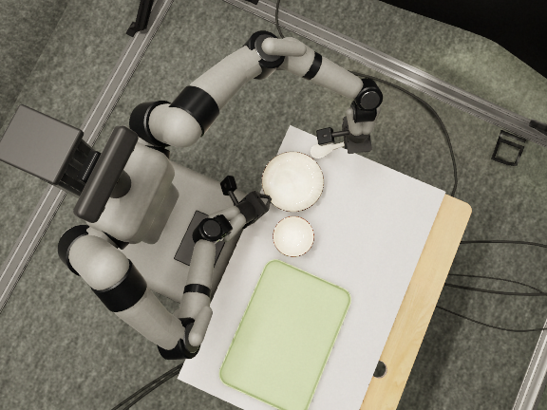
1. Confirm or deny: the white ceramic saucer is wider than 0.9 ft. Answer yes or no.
No
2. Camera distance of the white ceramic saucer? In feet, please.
Approx. 5 ft
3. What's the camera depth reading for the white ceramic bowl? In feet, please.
Approx. 5 ft
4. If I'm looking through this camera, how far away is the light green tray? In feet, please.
Approx. 5 ft
